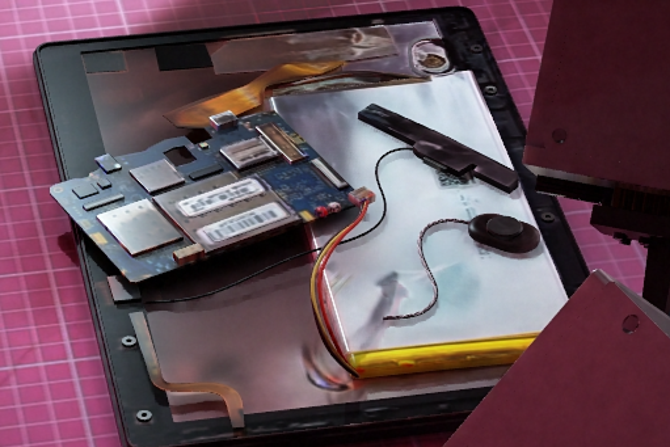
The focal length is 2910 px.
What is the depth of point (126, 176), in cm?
102.3
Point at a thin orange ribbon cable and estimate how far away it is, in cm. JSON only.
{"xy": [146, 346], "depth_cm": 95.0}
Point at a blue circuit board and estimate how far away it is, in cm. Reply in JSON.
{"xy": [286, 174], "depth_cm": 102.6}
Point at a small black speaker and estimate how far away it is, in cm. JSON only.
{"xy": [498, 230], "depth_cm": 100.3}
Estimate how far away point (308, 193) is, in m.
1.018
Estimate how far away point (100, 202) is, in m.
1.008
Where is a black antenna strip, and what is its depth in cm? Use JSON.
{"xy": [432, 140], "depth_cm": 104.8}
